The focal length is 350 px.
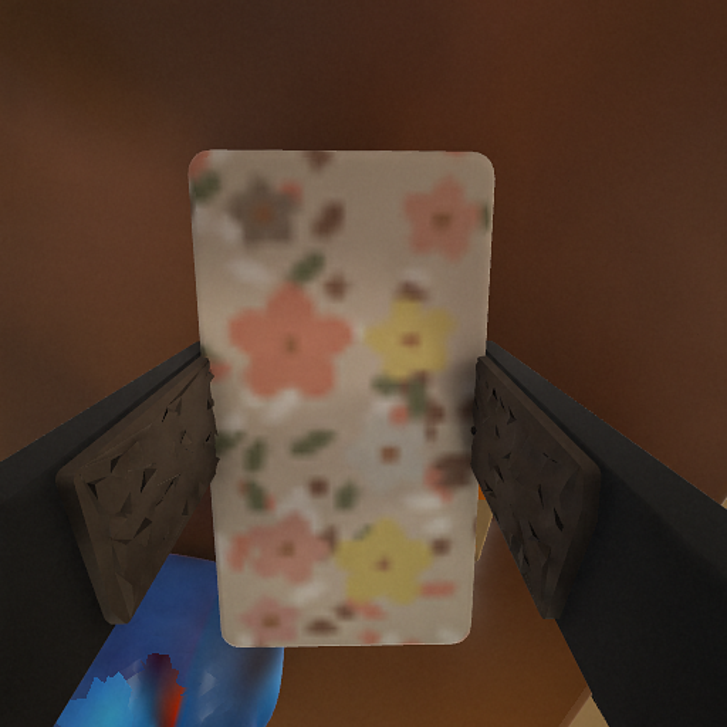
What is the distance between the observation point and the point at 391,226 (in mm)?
69

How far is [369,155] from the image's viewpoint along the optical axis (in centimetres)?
6.7

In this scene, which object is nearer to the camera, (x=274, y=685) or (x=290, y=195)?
(x=290, y=195)

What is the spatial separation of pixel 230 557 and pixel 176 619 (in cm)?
9.9

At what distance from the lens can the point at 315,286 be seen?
7.0 cm

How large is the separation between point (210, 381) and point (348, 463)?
1.32 inches

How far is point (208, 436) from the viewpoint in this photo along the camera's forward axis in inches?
2.81

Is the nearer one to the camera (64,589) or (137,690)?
(64,589)

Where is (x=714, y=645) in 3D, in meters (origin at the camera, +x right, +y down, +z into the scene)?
(0.026, 0.021, 0.026)

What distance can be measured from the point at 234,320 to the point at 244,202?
0.023 m

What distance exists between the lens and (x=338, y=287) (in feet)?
0.231

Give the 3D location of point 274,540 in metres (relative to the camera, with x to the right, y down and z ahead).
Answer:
(-0.020, 0.039, 0.079)

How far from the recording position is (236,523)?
0.255ft

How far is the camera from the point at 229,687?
0.456 feet

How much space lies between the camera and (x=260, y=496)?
0.252 feet

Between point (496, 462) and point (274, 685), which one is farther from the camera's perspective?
point (274, 685)

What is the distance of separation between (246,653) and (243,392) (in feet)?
0.462
